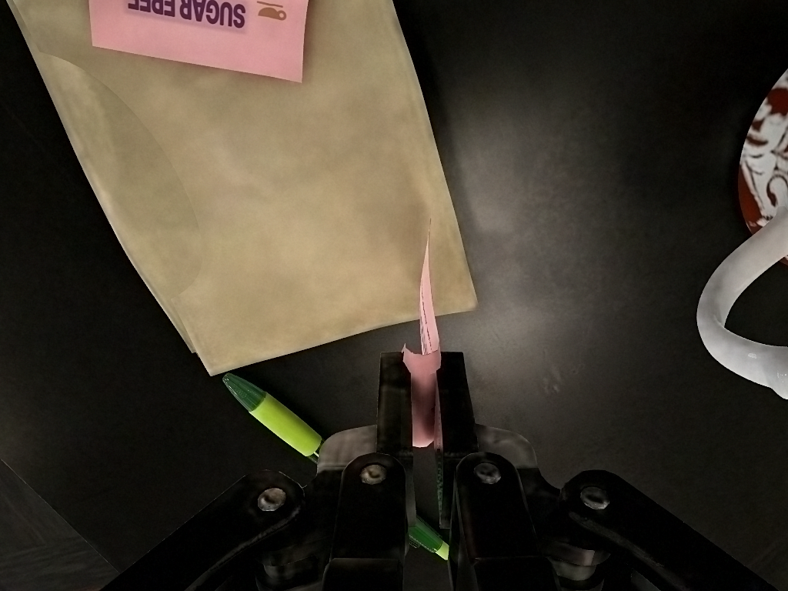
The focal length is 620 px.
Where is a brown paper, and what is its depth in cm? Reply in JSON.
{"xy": [153, 246], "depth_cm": 21.1}
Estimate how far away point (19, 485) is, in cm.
163.8
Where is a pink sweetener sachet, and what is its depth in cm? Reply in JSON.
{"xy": [426, 393], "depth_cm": 14.4}
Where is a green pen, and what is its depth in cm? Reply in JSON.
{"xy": [284, 429], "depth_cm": 25.0}
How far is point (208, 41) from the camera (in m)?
0.183
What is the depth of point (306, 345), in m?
0.235
